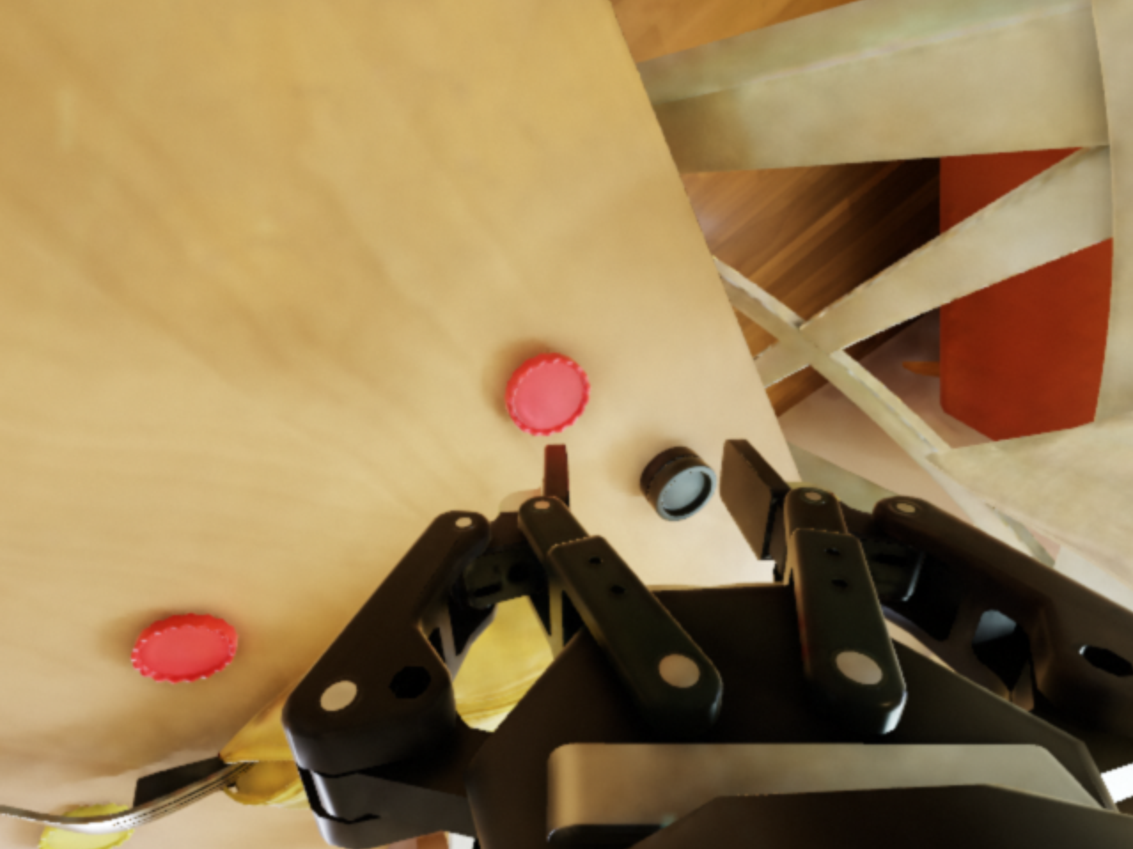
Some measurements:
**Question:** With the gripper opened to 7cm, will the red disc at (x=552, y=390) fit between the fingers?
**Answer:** Yes

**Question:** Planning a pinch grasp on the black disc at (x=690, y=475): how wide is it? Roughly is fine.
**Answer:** 3cm

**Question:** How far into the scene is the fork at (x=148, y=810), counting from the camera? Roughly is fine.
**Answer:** 18cm

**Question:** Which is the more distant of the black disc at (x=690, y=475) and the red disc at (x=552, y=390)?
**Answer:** The black disc

